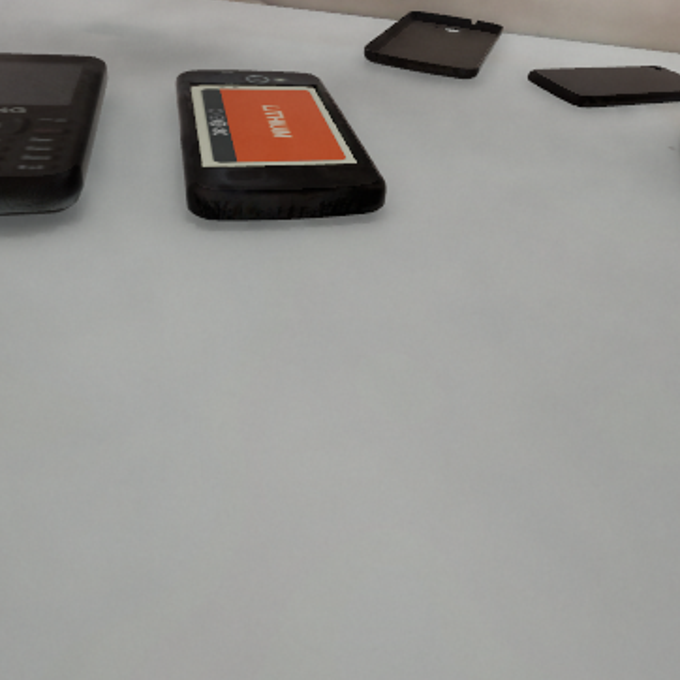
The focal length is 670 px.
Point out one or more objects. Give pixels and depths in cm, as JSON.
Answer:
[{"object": "black open back phone", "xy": [301, 194], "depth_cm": 21.8}, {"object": "orange phone battery", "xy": [233, 117], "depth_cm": 26.5}]

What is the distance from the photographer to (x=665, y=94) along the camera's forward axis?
0.356 metres

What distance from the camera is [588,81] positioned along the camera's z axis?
36.1cm

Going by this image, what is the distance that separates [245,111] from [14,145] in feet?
0.294

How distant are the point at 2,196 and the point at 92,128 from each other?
2.02 inches

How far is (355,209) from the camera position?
0.226 meters

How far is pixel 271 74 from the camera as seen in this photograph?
12.26 inches

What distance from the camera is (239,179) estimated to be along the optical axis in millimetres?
221

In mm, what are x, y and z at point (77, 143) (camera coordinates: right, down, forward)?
(-86, -66, 223)

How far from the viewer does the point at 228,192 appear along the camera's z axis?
214 millimetres

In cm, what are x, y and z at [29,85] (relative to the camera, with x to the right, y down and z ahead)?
(-12.1, -10.1, 26.2)

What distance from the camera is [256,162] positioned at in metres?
0.233

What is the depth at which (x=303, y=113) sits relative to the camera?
0.274 metres

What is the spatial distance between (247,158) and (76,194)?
0.057 m
